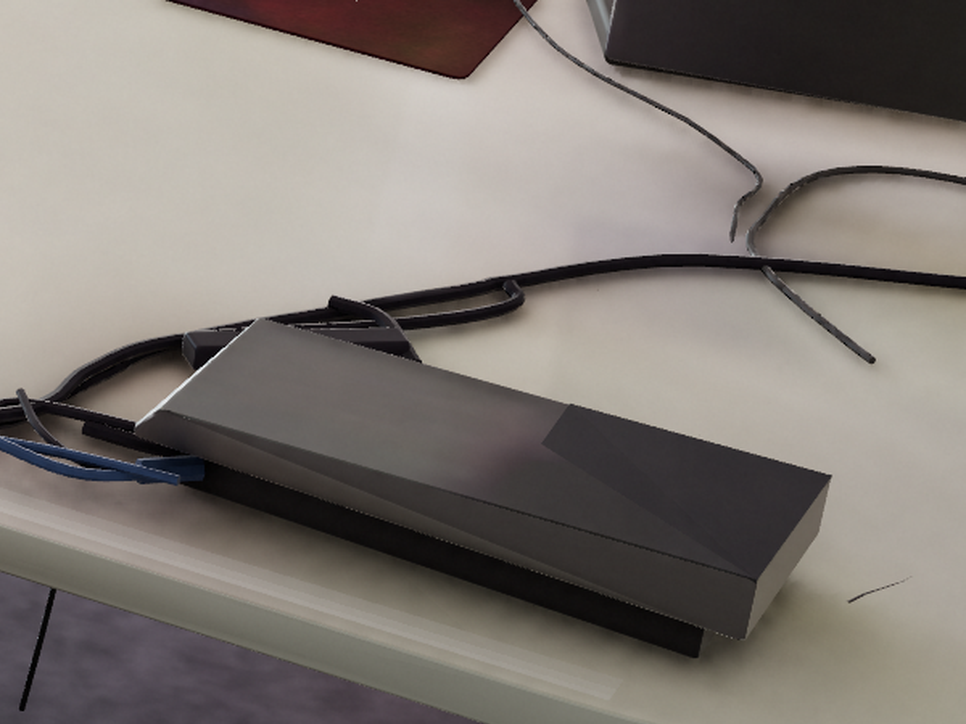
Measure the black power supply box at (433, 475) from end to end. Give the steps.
Actual span ~ 26.4 cm
Edges: (162, 401), (790, 574)
Span in the image = sqrt((790 - 162)**2 + (574 - 401)**2) = 651 px
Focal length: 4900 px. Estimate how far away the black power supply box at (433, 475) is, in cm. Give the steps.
Depth = focal length * actual span / span in the image = 4900 * 26.4 / 651 = 198.7 cm
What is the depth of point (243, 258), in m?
2.252
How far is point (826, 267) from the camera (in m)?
2.322
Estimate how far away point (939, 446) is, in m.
2.179
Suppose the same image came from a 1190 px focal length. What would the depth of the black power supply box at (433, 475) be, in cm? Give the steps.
Depth = focal length * actual span / span in the image = 1190 * 26.4 / 651 = 48.3 cm
